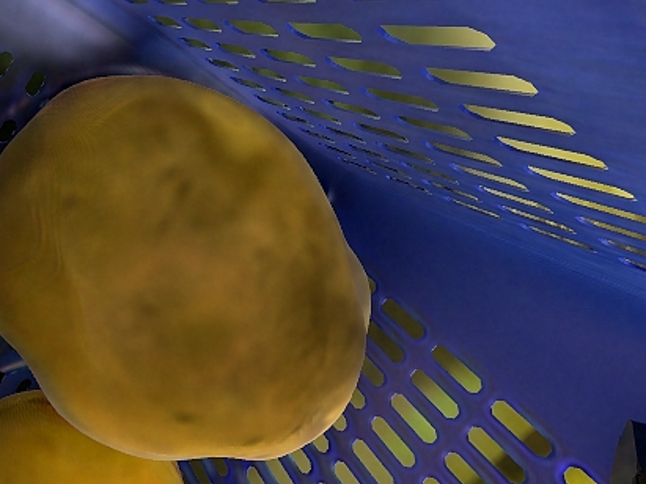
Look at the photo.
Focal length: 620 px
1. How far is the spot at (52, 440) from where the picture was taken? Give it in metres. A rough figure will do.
0.12 m.
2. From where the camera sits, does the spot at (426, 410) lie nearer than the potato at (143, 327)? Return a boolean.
false
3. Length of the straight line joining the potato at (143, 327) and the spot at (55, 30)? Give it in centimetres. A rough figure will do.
That's roughly 7 cm.
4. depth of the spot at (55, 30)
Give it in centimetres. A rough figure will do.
Estimated at 12 cm.
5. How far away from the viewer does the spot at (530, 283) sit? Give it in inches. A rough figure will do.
About 5 in from the camera.
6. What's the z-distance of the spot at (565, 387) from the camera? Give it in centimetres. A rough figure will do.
Around 13 cm.
